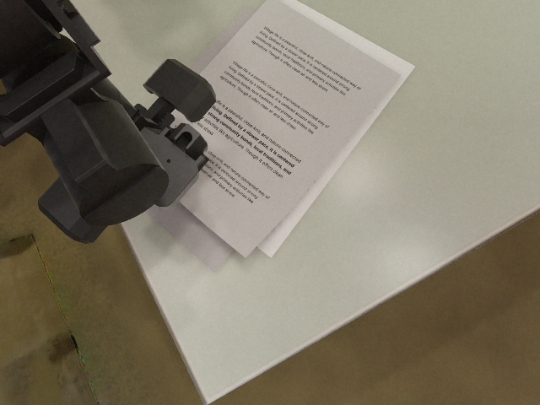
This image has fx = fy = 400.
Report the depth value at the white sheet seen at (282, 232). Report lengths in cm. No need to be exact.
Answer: around 46 cm
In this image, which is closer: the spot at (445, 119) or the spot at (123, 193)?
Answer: the spot at (123, 193)
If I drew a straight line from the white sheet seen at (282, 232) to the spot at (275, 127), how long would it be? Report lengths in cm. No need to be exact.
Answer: around 13 cm
